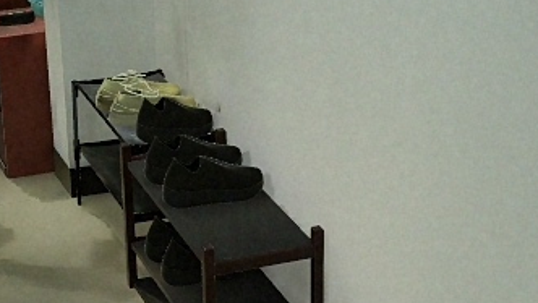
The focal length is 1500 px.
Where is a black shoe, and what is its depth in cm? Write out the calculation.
Pixel: (195, 192)
Opposite edges: (163, 184), (263, 177)
Size in the image = √((263 - 163)² + (184 - 177)²) = 100 px
True size ≈ 24.8 cm
Depth = focal length · true size / size in the image = 1500 · 24.8 / 100 = 372.0 cm
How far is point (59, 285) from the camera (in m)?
4.013
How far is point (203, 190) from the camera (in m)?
3.572
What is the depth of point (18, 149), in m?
4.646
